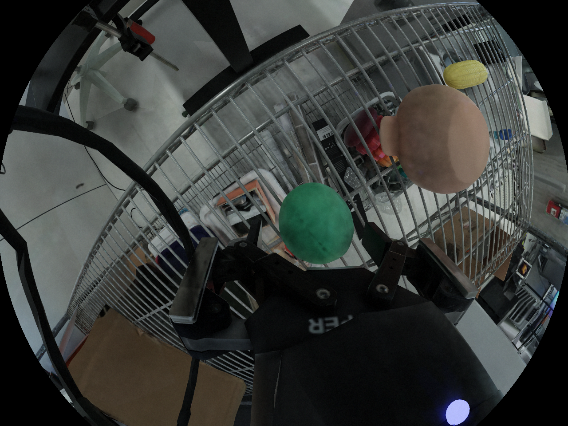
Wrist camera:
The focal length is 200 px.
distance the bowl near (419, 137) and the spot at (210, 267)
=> Best guess: 18.1 cm.
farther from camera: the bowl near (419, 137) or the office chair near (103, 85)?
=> It's the office chair.
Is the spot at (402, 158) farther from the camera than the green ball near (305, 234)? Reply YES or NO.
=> YES
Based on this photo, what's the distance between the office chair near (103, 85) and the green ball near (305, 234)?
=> Roughly 117.7 cm.
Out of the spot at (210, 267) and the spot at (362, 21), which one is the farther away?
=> Probably the spot at (362, 21).
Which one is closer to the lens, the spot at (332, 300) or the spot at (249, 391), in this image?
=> The spot at (332, 300), by the look of it.
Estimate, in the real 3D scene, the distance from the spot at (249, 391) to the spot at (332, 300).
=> Looks like 60.2 cm.
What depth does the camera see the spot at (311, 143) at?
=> The spot at (311, 143) sits about 66.8 cm away.
